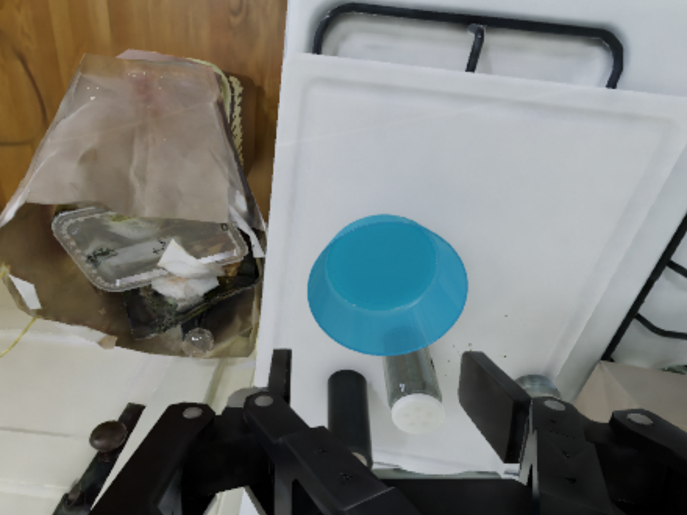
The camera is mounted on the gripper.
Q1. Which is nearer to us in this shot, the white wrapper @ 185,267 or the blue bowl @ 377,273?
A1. the blue bowl

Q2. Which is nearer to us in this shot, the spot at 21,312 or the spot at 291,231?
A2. the spot at 291,231

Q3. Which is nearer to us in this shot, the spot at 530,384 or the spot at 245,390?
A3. the spot at 245,390

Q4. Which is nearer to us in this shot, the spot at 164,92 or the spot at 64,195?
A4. the spot at 64,195

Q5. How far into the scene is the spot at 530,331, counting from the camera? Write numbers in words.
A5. four hundred five millimetres

